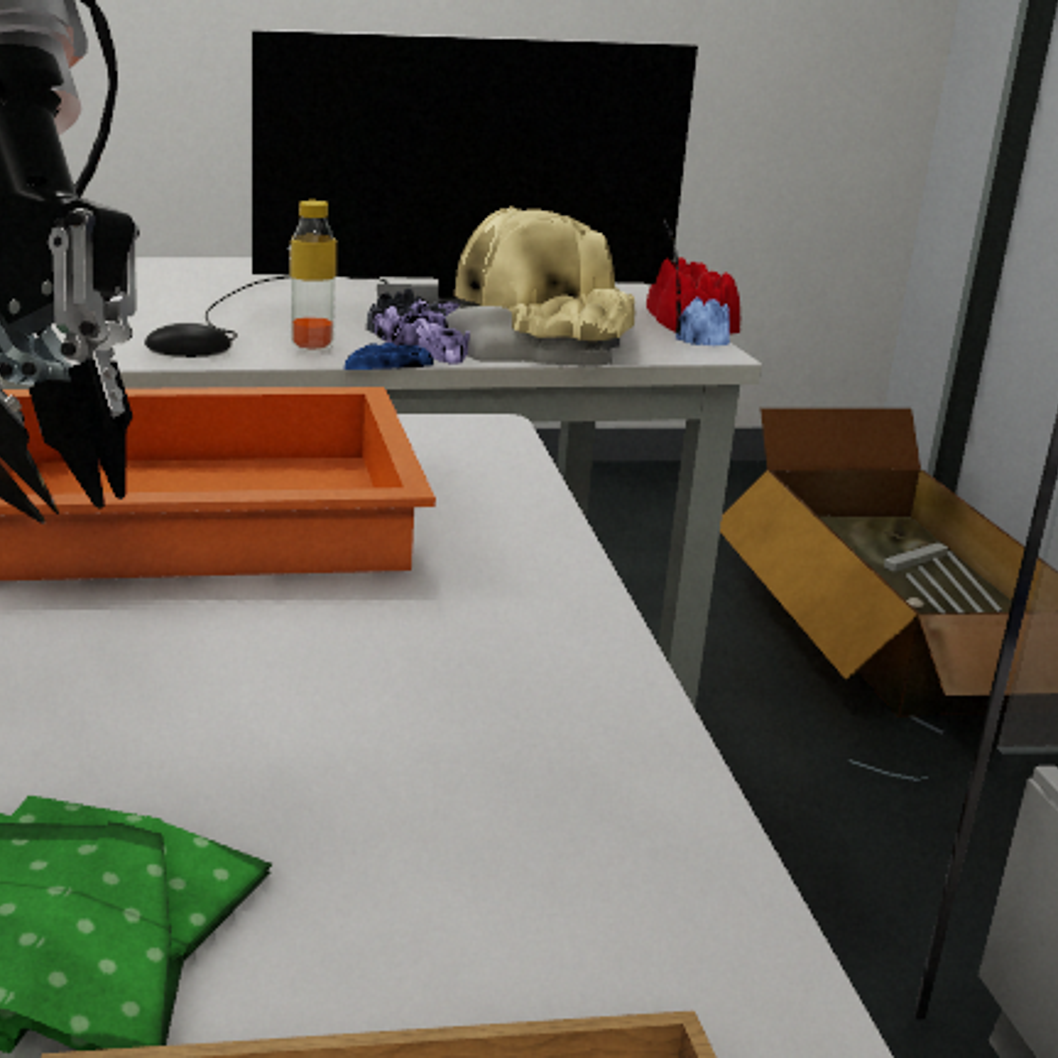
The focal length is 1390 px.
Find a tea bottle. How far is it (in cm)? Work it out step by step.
Pixel: (317, 233)
Edge pixels: (312, 201), (312, 352)
Size in the image = 352 - 201 = 151 px
True size ~ 17.4 cm
Depth = focal length * true size / size in the image = 1390 * 17.4 / 151 = 160.2 cm
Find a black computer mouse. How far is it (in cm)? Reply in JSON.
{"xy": [197, 334], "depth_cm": 160.1}
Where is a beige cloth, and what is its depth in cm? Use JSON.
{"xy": [535, 268], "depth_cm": 166.0}
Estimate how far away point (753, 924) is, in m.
0.731
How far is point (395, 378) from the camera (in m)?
1.600
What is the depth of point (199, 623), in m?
1.029
